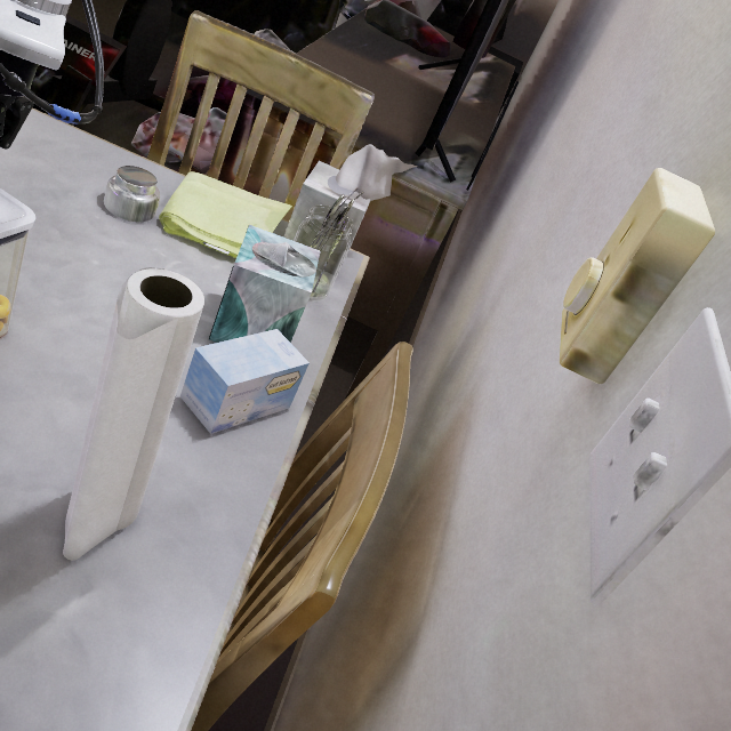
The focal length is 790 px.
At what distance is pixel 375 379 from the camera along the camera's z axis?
3.308 ft

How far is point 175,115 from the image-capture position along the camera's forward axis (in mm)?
1727

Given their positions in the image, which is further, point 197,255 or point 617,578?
point 197,255

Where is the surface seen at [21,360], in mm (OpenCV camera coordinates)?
(-401, -6, 921)

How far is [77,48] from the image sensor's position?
2408 millimetres

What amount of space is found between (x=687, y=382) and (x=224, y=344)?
65.3cm

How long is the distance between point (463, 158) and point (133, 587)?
5.416 ft

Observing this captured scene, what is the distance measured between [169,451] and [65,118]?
372 mm

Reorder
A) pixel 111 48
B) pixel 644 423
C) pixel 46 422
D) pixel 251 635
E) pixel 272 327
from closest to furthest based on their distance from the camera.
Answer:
pixel 644 423 < pixel 251 635 < pixel 46 422 < pixel 272 327 < pixel 111 48

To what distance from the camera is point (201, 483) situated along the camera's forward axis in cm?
88.2

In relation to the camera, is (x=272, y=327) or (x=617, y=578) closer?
(x=617, y=578)

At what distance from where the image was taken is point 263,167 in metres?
2.026

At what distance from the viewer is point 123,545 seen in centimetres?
78.5

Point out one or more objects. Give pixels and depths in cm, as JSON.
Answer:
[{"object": "silver round jar lid", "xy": [133, 179], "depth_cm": 120.3}, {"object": "yellow green cloth", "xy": [232, 210], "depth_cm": 132.0}, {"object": "light blue box", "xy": [244, 394], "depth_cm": 93.4}, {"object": "chair", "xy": [336, 112], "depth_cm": 169.3}, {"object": "teal tissue box", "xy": [278, 270], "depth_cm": 103.3}, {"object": "white paper towel roll", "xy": [158, 329], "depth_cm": 61.8}]

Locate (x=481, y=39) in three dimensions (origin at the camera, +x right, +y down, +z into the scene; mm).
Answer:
(253, -713, 1727)

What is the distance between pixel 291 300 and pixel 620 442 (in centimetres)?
65.6

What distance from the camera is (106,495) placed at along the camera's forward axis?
723 mm

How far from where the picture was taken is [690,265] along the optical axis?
46.9cm
